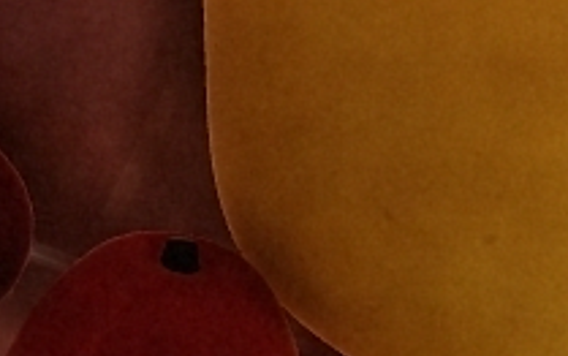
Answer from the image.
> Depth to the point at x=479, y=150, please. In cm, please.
Approx. 4.3 centimeters
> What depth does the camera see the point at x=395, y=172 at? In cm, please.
Approx. 4.5 centimeters
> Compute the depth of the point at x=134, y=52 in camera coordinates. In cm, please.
Approx. 8.1 centimeters
